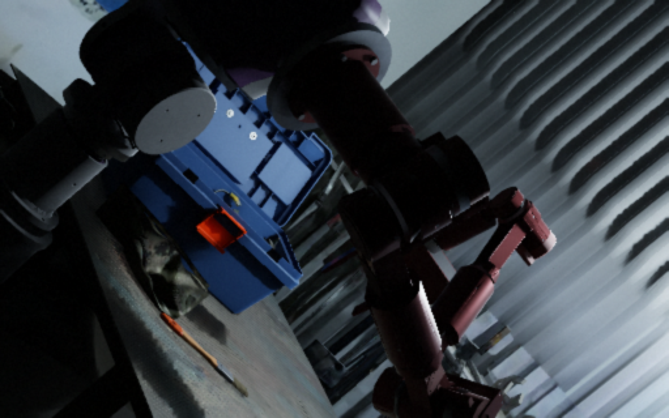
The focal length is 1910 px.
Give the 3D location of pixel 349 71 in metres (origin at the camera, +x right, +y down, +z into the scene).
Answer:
(0.019, -0.171, 2.361)

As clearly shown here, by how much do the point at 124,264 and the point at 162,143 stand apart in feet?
0.977

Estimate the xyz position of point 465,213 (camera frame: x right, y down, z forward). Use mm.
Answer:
(162, 6, 2346)

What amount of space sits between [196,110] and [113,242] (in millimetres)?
359

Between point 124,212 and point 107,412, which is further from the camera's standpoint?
point 107,412

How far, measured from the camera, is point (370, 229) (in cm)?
226.1

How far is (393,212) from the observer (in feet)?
7.455

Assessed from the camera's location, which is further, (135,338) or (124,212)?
(124,212)

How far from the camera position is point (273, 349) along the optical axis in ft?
10.167

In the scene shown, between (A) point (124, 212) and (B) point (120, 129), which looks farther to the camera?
(A) point (124, 212)

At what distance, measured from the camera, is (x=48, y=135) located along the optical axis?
8.144 feet

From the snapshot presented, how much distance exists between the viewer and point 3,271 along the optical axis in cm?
251.9

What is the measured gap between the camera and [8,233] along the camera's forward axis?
2477 millimetres

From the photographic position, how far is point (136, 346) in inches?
98.56

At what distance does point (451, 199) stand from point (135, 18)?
20.21 inches

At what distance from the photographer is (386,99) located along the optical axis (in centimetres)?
234.9

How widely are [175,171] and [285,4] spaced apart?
0.547m
